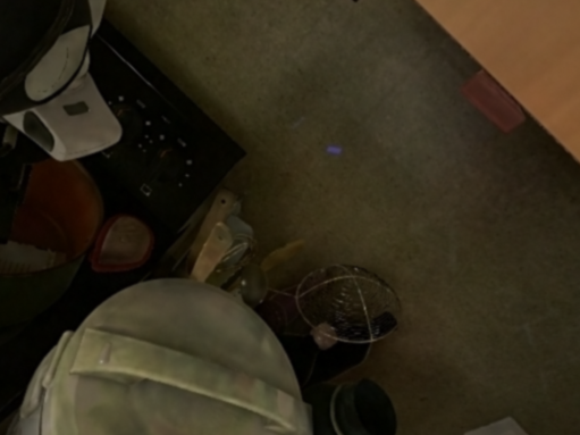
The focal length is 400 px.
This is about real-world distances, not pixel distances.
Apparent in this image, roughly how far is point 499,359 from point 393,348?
6.27 inches

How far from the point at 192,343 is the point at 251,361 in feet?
0.230

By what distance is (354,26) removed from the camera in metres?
0.495

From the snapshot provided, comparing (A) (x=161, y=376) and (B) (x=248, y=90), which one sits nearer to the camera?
(A) (x=161, y=376)

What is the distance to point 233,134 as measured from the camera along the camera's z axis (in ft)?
2.017

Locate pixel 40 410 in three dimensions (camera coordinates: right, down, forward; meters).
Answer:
(-0.208, 0.161, 0.327)

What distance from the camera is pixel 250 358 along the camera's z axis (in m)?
0.440

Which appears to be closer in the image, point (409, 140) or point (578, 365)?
point (409, 140)

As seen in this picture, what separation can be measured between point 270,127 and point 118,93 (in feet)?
0.688

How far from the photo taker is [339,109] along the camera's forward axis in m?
0.544

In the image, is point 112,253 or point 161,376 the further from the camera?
point 112,253

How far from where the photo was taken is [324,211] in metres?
0.618

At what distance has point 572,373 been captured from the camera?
0.593 meters

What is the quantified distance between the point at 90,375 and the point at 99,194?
0.266 m

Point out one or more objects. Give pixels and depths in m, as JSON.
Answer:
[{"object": "wooden spatula", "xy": [221, 231], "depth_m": 0.461}]

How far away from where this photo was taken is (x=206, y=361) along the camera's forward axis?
366mm

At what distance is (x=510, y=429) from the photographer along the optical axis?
0.668 meters

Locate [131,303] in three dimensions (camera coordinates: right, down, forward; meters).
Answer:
(-0.158, 0.086, 0.393)
